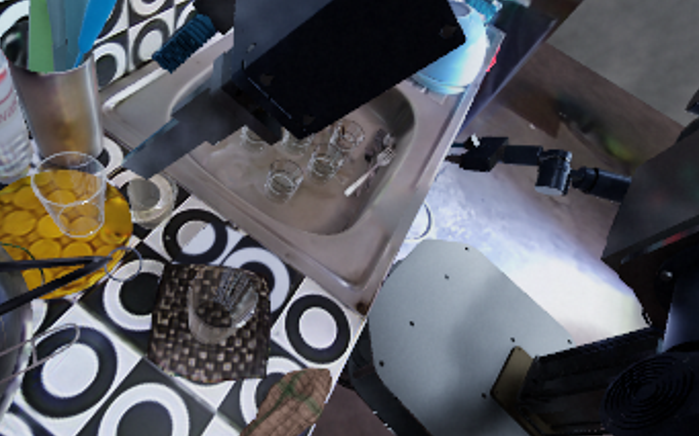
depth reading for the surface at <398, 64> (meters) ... 0.15
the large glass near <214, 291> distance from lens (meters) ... 0.45
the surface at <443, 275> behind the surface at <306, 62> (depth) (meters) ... 1.03
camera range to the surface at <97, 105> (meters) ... 0.44
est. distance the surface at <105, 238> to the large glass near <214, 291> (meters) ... 0.15
